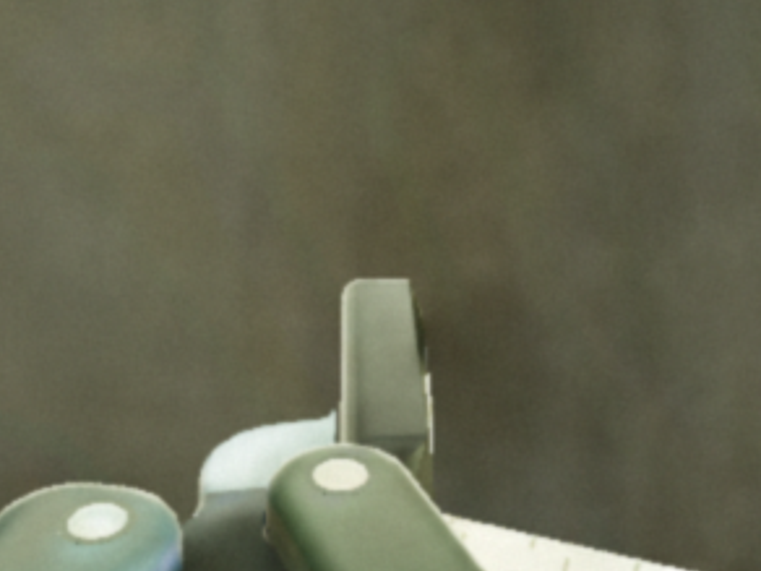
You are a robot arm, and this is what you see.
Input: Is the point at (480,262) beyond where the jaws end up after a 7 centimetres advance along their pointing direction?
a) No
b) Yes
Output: b)
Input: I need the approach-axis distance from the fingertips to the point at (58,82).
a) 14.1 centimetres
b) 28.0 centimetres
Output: a)
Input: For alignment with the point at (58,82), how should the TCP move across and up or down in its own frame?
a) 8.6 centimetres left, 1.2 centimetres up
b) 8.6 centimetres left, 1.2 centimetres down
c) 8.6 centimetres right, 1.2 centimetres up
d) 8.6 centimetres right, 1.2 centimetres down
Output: b)
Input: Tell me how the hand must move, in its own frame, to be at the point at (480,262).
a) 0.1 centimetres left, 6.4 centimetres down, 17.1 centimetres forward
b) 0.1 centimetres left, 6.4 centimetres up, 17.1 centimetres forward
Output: a)
